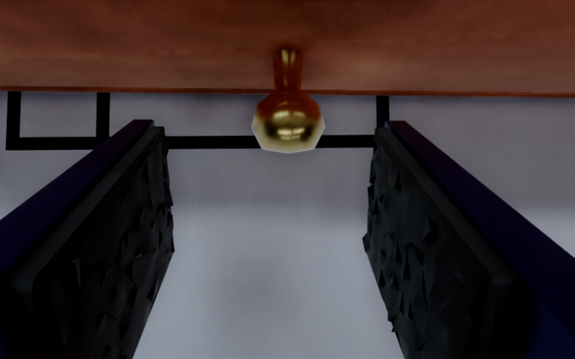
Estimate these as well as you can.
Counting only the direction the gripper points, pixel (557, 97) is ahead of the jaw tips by 1.7 in.
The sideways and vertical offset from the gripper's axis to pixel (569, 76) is 2.6 in right and 0.7 in up.
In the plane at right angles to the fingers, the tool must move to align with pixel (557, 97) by 3.0 in right and 0.3 in up.
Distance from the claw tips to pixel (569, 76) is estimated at 2.9 in.
